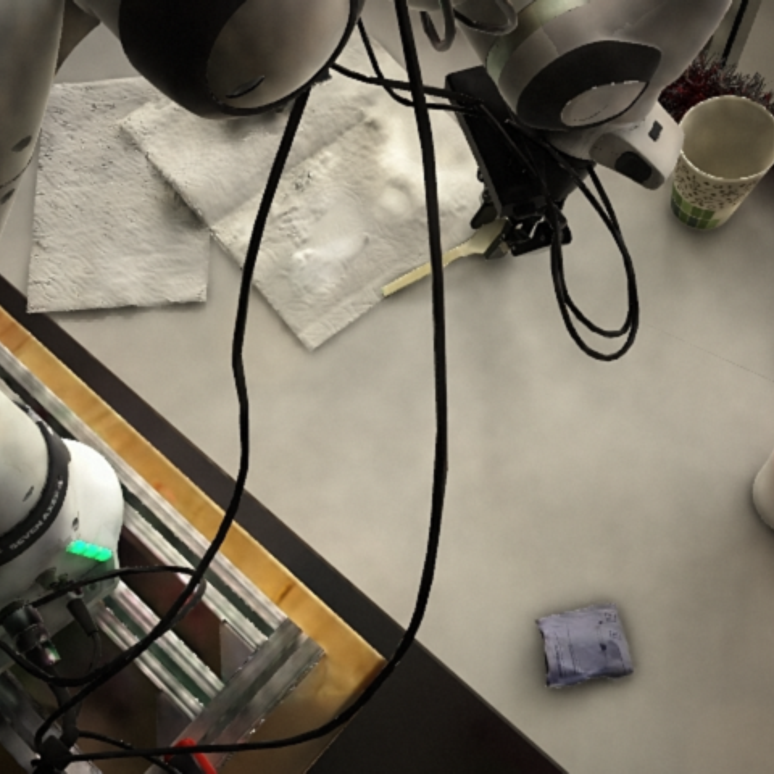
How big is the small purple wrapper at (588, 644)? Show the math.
Physical span ~ 7.1 cm
Endpoints: (545, 652), (625, 638)
Span in the image = sqrt((625 - 545)**2 + (652 - 638)**2) = 81 px
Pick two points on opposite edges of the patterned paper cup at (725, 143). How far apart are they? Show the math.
Physical span ~ 12.7 cm
Endpoints: (671, 209), (759, 103)
Span in the image = sqrt((759 - 671)**2 + (209 - 103)**2) = 138 px
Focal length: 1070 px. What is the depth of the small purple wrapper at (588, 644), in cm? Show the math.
Distance = focal length * physical span / span in the image = 1070 * 7.1 / 81 = 93.8 cm
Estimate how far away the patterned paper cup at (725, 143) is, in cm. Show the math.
Distance = focal length * physical span / span in the image = 1070 * 12.7 / 138 = 98.5 cm
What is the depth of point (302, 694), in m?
0.898
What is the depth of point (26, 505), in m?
0.771
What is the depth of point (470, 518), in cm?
96.9
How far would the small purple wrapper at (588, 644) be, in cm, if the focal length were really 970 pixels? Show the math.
Distance = focal length * physical span / span in the image = 970 * 7.1 / 81 = 85.0 cm
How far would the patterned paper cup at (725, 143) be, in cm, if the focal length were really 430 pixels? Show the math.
Distance = focal length * physical span / span in the image = 430 * 12.7 / 138 = 39.6 cm
